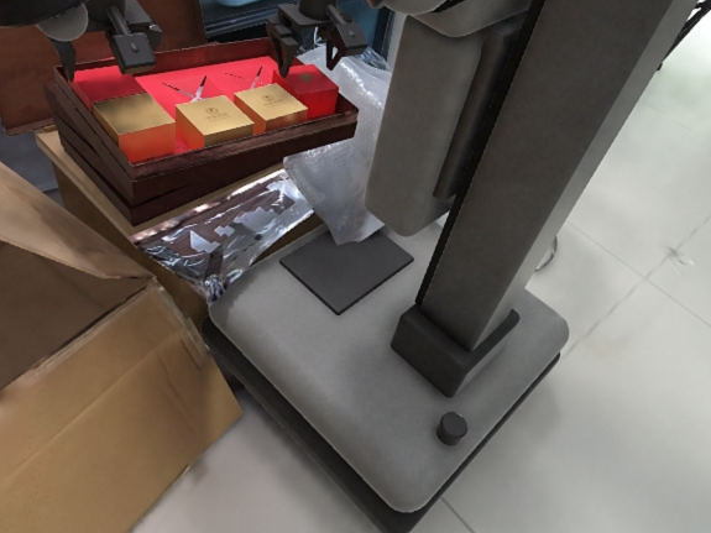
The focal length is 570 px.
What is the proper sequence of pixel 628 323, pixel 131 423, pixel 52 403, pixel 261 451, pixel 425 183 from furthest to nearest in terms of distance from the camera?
pixel 628 323 > pixel 261 451 > pixel 131 423 > pixel 52 403 > pixel 425 183

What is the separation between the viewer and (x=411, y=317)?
84.7 centimetres

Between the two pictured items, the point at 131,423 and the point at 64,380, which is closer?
the point at 64,380

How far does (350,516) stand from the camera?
0.918 m

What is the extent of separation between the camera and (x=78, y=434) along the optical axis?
78.6 centimetres

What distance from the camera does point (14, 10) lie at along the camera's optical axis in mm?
361

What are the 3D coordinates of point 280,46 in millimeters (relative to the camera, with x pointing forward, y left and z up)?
(883, 118, 344)

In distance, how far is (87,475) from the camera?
0.797 metres

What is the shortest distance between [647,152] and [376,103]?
1.110 metres

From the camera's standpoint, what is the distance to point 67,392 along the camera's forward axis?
2.546 feet

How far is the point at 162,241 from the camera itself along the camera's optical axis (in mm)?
900

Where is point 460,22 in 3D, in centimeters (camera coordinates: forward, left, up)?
(52.9, -9.9, 22.9)

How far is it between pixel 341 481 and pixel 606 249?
0.953 meters

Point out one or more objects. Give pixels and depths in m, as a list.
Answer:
- plain gold box (147, 137): 0.764 m
- brown container (304, 139): 0.892 m

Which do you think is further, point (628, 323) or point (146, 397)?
point (628, 323)

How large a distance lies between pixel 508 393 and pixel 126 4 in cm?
78.6

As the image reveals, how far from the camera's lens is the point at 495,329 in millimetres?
857

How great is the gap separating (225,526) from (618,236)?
3.860 feet
